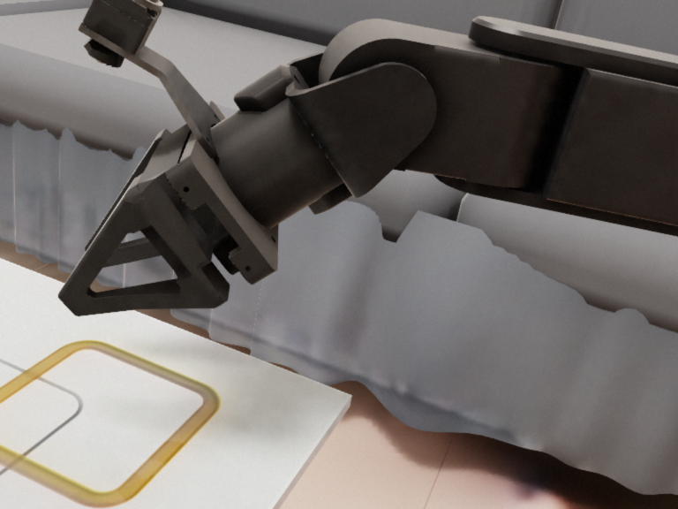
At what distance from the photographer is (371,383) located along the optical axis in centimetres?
100.1

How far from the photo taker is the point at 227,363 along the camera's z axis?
1.435ft

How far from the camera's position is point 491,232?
87.4cm

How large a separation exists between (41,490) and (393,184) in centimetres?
64.2

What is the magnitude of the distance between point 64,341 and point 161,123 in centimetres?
62.2

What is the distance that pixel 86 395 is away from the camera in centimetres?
39.1

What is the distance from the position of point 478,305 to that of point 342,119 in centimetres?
61.6

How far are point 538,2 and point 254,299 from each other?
76.5 cm

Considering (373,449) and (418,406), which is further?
(373,449)

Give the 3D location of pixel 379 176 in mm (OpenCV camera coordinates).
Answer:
(18, -35, 321)

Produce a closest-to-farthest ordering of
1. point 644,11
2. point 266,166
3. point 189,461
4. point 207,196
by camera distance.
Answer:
point 207,196 < point 266,166 < point 189,461 < point 644,11

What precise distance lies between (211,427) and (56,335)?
122 mm

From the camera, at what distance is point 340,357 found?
38.83 inches

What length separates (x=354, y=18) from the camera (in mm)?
1440

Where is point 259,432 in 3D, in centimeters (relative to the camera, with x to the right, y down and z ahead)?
(-4.3, 9.6, 38.7)

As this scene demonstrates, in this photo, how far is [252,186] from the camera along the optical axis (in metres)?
0.33

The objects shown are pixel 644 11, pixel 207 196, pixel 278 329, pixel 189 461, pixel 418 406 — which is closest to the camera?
pixel 207 196

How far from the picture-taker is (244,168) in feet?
1.07

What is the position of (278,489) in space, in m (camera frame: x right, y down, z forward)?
(-0.030, 0.115, 0.353)

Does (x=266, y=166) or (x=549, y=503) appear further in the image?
(x=549, y=503)

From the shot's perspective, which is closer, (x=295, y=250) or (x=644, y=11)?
(x=295, y=250)

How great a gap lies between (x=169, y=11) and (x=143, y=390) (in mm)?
1362

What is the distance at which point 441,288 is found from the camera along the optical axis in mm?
896
